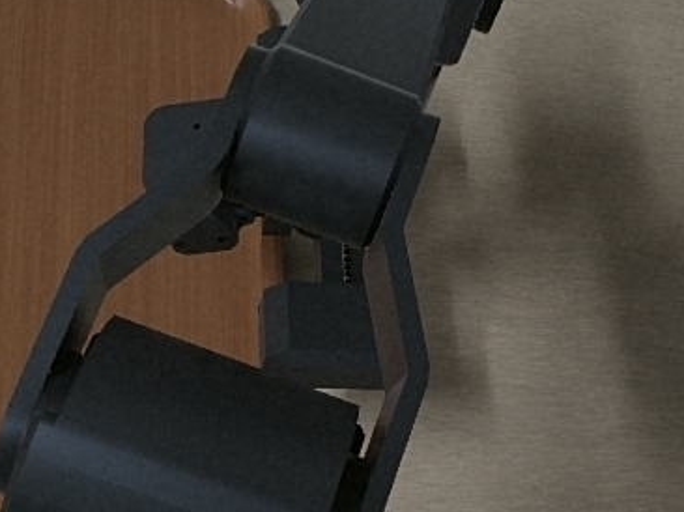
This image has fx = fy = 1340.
In this image, the depth of the surface at (70,294) is roughly 29.2 centimetres.
The surface at (75,92) has a depth from the camera of 73.6 centimetres.
The front-to-back separation from the surface at (189,191) back to the surface at (262,327) is 28.3 centimetres.
As for the surface at (613,434) and the surface at (301,212), the farther away is the surface at (613,434).
From where the picture was taken, the surface at (484,66) is about 81.3 centimetres away.
